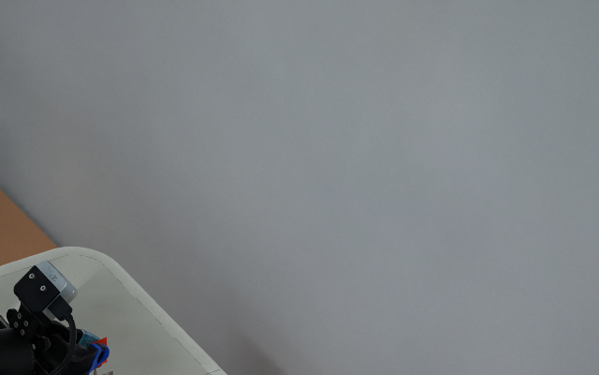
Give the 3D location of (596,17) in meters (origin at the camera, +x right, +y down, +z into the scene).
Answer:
(0.288, -0.165, 2.211)

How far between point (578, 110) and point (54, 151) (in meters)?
1.025

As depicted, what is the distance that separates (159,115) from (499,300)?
614mm

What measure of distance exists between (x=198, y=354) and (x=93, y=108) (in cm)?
49.3

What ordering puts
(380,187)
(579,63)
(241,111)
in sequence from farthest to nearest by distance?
(241,111), (380,187), (579,63)

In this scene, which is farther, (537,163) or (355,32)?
(355,32)

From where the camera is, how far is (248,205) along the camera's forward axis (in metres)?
2.760

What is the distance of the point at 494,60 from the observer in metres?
2.343

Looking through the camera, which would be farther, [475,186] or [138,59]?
[138,59]

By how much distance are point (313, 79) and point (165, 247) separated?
43.7cm

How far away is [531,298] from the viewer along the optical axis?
2396mm

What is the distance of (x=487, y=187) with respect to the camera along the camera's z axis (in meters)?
2.404

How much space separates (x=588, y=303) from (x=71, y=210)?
980mm

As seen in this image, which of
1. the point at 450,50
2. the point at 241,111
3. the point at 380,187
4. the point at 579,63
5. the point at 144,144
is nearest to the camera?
the point at 579,63

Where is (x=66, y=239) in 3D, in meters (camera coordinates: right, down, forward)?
(-0.319, 0.071, 3.125)

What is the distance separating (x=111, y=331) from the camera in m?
2.626

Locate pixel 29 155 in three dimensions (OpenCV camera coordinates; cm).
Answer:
(-37.2, -4.5, 314.5)

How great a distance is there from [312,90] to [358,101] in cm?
8.2

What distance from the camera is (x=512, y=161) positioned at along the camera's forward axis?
2.362 m

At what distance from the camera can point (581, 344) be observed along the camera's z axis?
2352 millimetres

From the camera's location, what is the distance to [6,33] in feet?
10.197

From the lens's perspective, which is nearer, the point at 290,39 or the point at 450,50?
the point at 450,50

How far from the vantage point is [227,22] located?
8.840 feet
